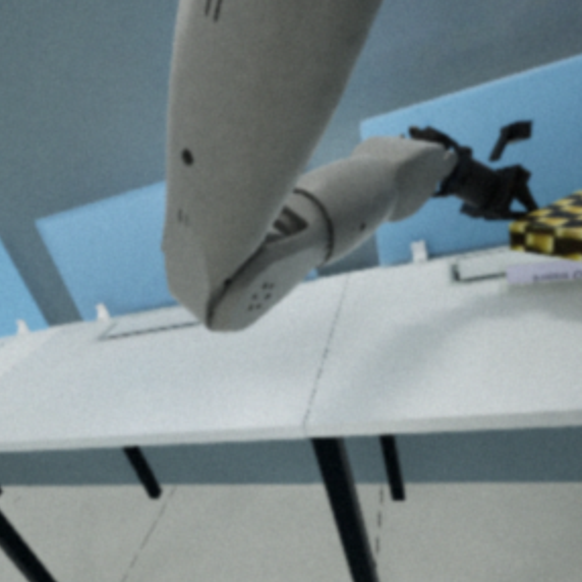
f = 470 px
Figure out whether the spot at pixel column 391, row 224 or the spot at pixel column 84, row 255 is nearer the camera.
spot at pixel column 391, row 224
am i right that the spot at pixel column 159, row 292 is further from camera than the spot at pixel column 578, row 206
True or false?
True
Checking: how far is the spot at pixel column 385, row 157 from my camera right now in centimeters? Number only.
64.4
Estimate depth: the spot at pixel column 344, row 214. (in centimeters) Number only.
53.9
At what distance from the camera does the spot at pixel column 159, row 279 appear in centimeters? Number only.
128.9
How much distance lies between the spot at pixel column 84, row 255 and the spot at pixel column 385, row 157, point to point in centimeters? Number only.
97.3
